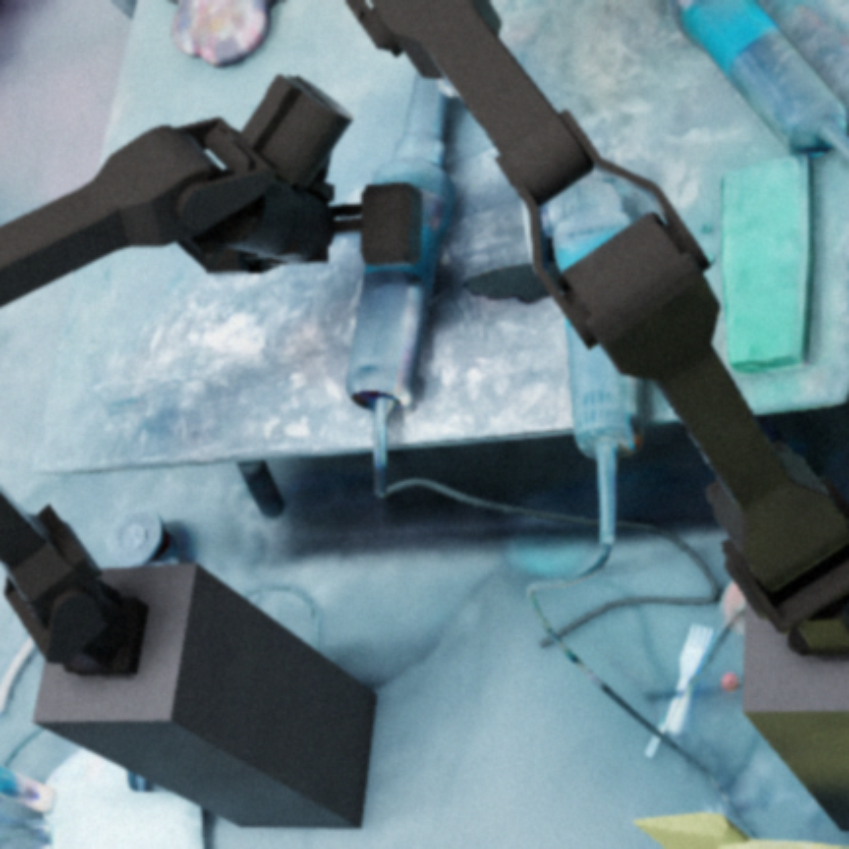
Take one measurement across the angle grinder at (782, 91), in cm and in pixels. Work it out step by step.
Real size ~ 5.8 cm
Endpoints: (756, 115), (812, 65)
Size in pixels = sqrt((812 - 756)**2 + (115 - 65)**2) = 75 px
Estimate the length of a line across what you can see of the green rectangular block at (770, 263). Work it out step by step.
Real size ~ 7.2 cm
Endpoints: (721, 263), (813, 263)
Size in pixels = 813 - 721 = 92 px
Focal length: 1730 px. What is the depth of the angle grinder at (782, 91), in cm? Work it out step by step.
Distance = focal length * real size / size in pixels = 1730 * 5.8 / 75 = 133.8 cm
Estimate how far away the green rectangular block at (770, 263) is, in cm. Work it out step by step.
Distance = focal length * real size / size in pixels = 1730 * 7.2 / 92 = 135.4 cm
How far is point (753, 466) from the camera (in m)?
1.079
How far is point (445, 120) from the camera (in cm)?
155.5
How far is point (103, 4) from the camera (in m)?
2.432
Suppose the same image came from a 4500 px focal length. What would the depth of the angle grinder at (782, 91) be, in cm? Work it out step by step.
Distance = focal length * real size / size in pixels = 4500 * 5.8 / 75 = 348.0 cm
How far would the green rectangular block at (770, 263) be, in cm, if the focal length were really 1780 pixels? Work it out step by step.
Distance = focal length * real size / size in pixels = 1780 * 7.2 / 92 = 139.3 cm
